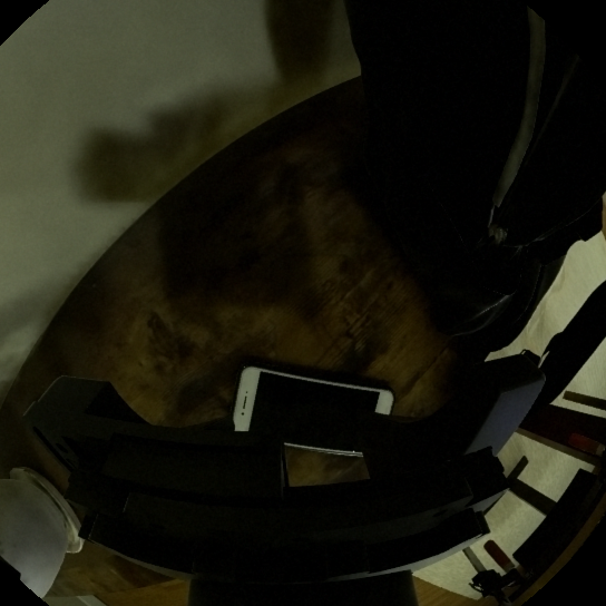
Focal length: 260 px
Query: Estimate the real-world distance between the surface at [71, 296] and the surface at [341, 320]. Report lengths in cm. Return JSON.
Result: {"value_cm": 28.3}
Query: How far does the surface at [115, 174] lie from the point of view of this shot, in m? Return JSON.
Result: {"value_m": 0.176}
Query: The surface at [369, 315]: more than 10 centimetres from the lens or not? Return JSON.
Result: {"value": true}
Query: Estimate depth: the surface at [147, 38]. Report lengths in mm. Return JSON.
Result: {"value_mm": 89}
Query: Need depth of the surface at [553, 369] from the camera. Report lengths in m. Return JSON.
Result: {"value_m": 0.159}
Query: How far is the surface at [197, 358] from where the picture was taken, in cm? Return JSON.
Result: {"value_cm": 21.5}
